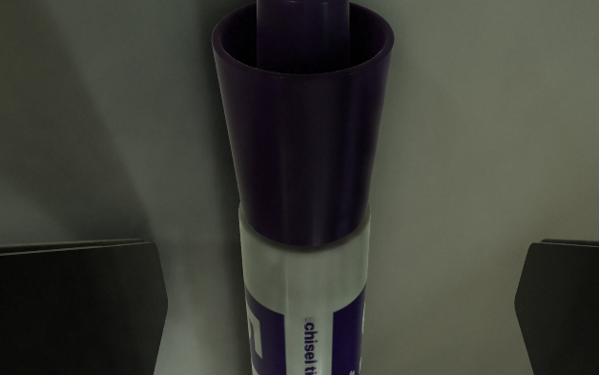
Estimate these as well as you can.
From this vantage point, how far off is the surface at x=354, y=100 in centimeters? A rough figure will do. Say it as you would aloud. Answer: Seven centimetres
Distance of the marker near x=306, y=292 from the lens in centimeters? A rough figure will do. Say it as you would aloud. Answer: Eight centimetres
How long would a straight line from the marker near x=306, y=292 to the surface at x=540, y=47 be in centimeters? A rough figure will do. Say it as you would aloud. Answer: Six centimetres
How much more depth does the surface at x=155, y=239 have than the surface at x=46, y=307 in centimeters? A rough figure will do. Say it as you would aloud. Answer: Four centimetres
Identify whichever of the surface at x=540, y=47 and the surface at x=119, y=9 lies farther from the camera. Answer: The surface at x=540, y=47
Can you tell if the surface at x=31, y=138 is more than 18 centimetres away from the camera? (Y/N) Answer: N
